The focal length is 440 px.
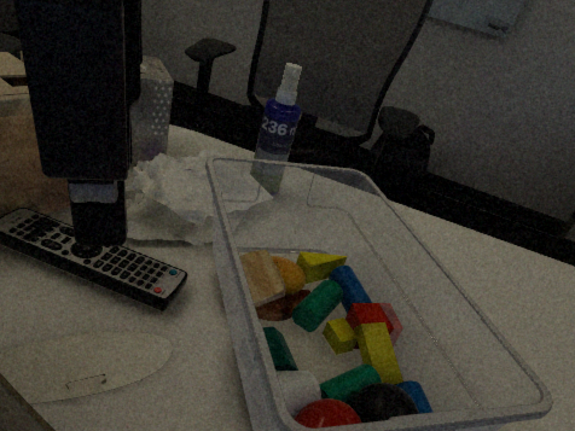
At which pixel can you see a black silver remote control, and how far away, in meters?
[62,250], 0.433 meters

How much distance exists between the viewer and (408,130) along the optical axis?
4.051 feet

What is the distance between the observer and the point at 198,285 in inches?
18.64

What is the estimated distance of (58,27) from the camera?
0.12 m

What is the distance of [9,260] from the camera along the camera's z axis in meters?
0.43

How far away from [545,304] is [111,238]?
615 mm

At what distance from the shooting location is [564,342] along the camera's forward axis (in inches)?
21.85

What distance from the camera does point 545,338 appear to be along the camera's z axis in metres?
0.55

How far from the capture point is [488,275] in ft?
2.11

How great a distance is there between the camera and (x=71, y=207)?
0.18 meters

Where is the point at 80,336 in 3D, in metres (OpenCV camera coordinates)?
(-0.181, 0.105, 0.376)

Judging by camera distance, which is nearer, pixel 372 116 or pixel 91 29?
pixel 91 29

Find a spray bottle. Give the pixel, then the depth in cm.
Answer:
(273, 146), 62.9 cm

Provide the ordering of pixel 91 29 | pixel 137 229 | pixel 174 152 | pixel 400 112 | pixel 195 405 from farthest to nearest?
pixel 400 112 → pixel 174 152 → pixel 137 229 → pixel 195 405 → pixel 91 29

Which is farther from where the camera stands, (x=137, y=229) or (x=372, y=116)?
(x=372, y=116)

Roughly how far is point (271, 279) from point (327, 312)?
6.8 centimetres

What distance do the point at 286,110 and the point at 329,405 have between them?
398mm

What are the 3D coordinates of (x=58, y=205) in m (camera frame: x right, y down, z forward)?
(-0.273, -0.011, 0.516)

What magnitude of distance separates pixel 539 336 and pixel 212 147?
561mm
